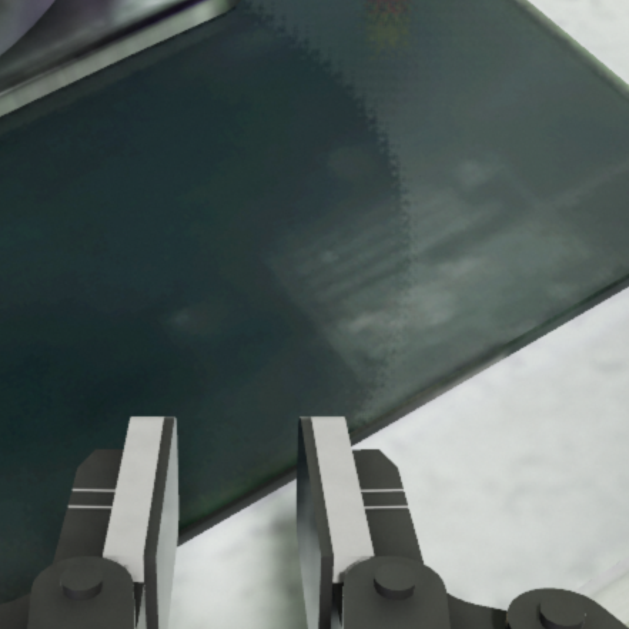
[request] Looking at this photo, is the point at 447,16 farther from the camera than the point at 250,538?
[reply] yep
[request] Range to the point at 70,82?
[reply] 362 mm
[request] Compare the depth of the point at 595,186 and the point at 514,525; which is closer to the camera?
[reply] the point at 514,525
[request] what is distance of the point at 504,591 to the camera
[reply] 271 mm
